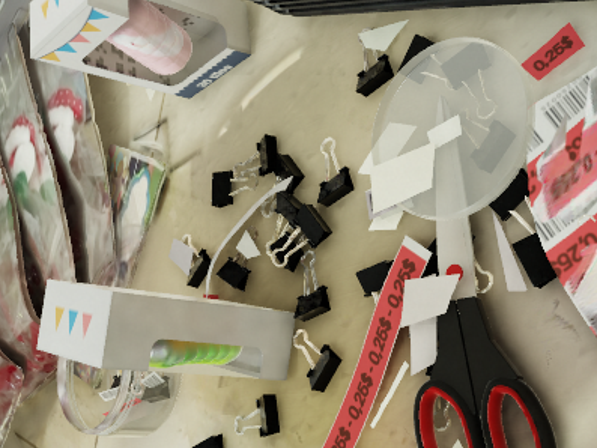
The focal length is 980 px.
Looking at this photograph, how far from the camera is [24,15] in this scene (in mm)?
901

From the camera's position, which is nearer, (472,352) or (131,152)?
(472,352)

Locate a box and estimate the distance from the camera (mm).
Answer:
[187,21], 684 mm

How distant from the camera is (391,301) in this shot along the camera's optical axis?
1.837 feet

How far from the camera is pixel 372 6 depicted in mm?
604

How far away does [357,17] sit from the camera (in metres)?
0.638

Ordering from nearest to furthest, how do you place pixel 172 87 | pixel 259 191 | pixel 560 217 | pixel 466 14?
pixel 560 217 → pixel 466 14 → pixel 259 191 → pixel 172 87

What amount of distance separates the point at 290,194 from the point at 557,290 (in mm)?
219

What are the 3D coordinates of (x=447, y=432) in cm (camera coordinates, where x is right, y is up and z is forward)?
(8.1, -11.3, 53.1)

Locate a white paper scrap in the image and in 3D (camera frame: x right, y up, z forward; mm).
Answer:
(414,164), at (65, 33, 548)

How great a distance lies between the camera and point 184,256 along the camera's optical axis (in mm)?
735

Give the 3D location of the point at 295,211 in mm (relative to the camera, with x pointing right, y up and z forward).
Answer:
(-2, 8, 640)

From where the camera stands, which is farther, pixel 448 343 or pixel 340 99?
pixel 340 99

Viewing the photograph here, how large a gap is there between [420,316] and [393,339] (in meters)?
0.032

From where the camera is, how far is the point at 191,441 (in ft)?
2.301

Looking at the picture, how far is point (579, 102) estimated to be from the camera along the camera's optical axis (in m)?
0.497

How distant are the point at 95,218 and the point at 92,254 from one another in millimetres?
30

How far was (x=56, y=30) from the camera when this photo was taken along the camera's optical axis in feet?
2.155

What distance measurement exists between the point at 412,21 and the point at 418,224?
5.02 inches

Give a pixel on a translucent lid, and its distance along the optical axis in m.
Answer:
(468, 83), 0.541 m
